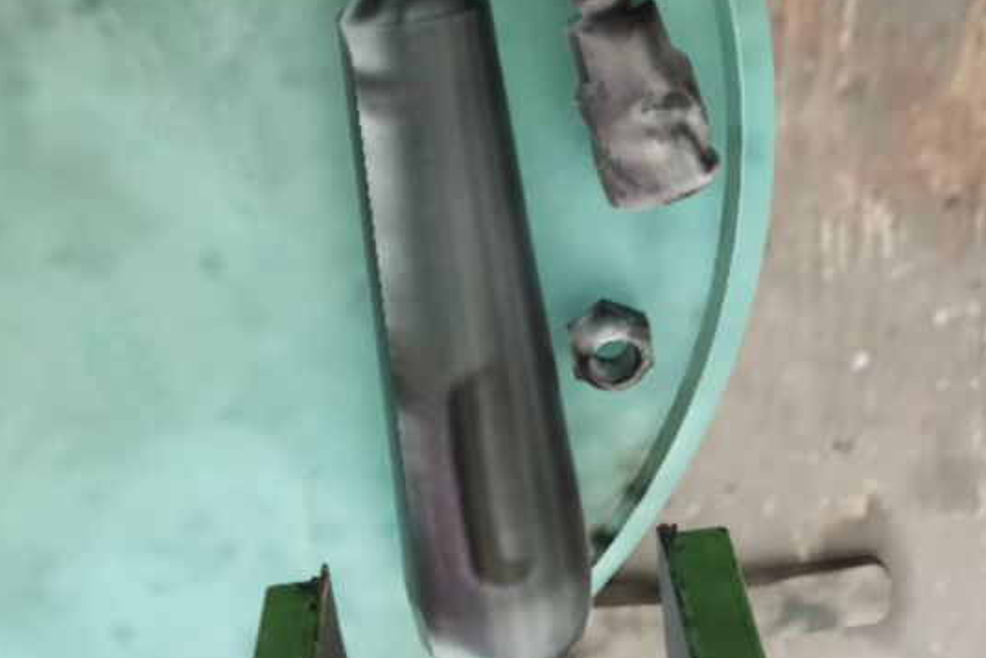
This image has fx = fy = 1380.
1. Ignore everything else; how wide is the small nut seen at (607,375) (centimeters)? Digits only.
1.0
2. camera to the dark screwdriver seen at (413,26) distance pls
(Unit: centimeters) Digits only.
13.9
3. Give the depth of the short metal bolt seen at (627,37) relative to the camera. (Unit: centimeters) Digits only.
14.7
